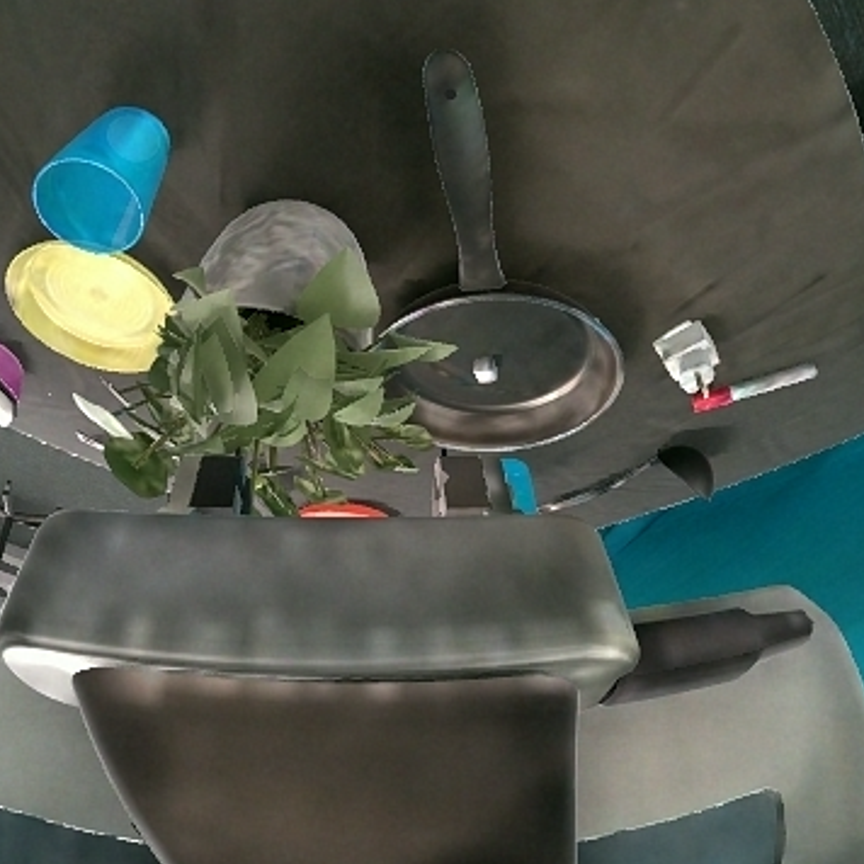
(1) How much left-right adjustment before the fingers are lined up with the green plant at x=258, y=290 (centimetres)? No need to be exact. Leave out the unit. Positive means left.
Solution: +5
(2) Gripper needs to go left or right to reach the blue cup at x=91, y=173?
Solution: left
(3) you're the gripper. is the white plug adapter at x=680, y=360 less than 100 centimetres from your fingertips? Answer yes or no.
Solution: Yes.
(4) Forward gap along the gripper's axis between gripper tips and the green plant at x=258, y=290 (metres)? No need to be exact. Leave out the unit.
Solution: 0.18
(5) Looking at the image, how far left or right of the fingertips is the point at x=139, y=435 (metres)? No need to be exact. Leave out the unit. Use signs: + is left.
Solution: +0.12
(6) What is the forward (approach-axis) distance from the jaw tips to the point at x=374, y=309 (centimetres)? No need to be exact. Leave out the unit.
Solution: 15
